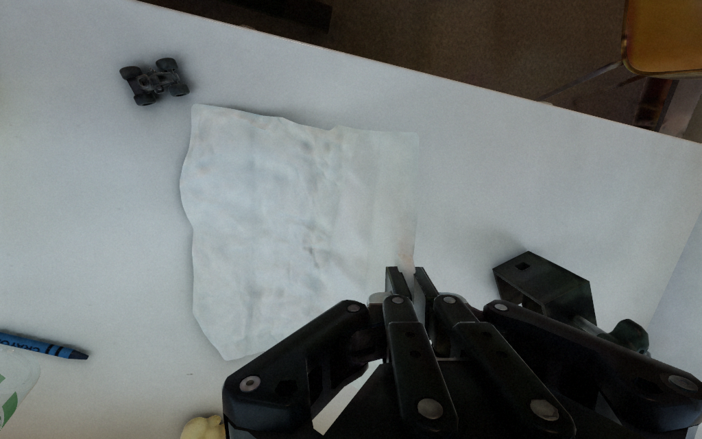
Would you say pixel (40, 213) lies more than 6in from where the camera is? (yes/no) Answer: yes
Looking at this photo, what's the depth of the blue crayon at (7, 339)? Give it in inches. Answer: 9.8
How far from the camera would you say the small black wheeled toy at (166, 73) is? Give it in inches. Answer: 8.5
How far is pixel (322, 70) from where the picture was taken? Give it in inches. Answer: 9.6
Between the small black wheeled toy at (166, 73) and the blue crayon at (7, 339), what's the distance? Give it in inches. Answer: 9.9
